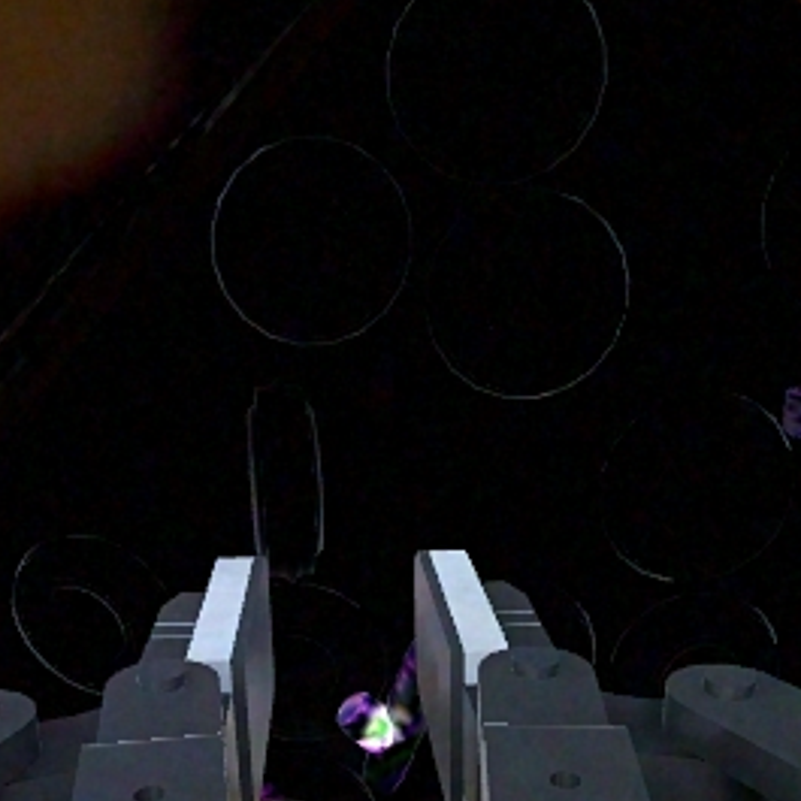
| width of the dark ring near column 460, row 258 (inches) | 2.0 |
